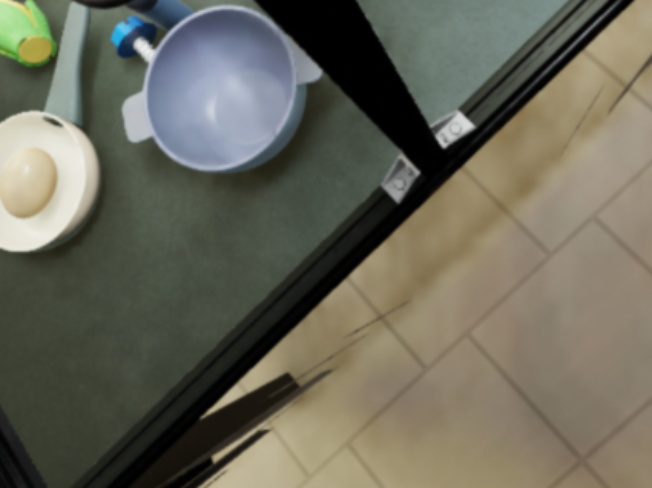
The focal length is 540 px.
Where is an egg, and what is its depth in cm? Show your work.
Pixel: (22, 201)
Opposite edges: (28, 147), (28, 217)
Span in pixels = 217 - 147 = 70 px
Physical span ~ 5.7 cm
Distance from the camera = focal length * physical span / span in pixels = 540 * 5.7 / 70 = 44.0 cm
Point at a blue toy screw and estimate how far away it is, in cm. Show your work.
Pixel: (123, 36)
Opposite edges: (112, 34), (153, 41)
Span in pixels = sqrt((153 - 112)**2 + (41 - 34)**2) = 42 px
Physical span ~ 3.4 cm
Distance from the camera = focal length * physical span / span in pixels = 540 * 3.4 / 42 = 43.7 cm
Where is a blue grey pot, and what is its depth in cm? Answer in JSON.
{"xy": [247, 98], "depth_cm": 43.0}
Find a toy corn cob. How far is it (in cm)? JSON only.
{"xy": [32, 36], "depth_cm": 45.4}
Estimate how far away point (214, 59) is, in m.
0.428
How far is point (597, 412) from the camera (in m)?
1.026
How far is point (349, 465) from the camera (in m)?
1.128
